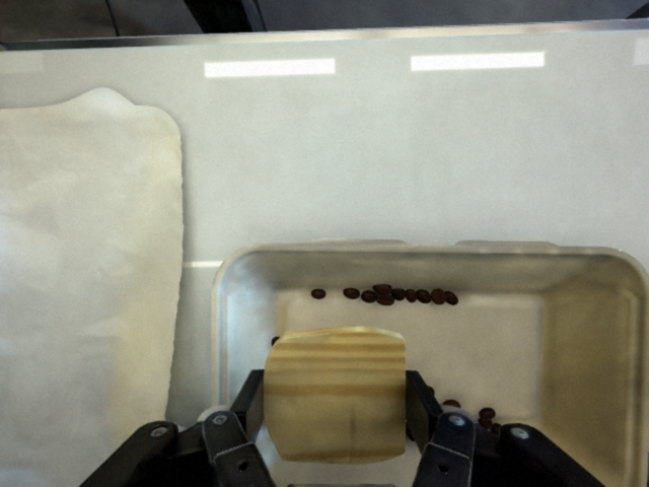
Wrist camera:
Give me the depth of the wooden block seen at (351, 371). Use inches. 5.5
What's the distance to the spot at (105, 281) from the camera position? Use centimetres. 20.4
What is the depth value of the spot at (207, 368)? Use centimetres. 20.6
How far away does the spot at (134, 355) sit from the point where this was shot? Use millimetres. 197
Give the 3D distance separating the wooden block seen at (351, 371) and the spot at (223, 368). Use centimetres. 7.4
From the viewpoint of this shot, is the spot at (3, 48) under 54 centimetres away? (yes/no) Yes.
